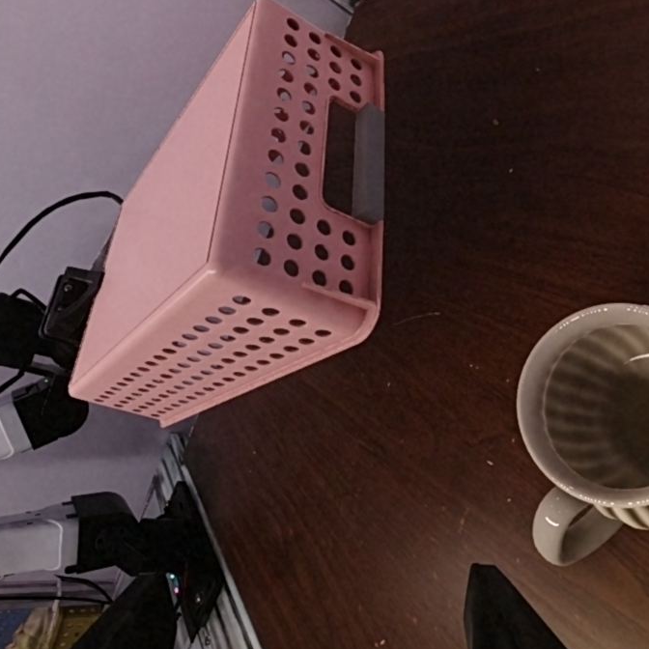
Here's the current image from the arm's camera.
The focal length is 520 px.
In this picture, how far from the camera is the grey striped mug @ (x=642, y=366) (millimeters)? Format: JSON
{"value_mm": 276}
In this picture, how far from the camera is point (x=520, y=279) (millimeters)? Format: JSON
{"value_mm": 366}
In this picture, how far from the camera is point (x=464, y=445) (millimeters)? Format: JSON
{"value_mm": 371}
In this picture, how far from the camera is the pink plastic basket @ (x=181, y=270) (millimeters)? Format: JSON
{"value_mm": 255}
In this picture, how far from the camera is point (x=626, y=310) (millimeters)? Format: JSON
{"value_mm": 221}
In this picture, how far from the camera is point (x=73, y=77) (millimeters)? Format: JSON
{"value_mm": 650}
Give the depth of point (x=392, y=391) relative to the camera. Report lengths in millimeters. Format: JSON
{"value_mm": 446}
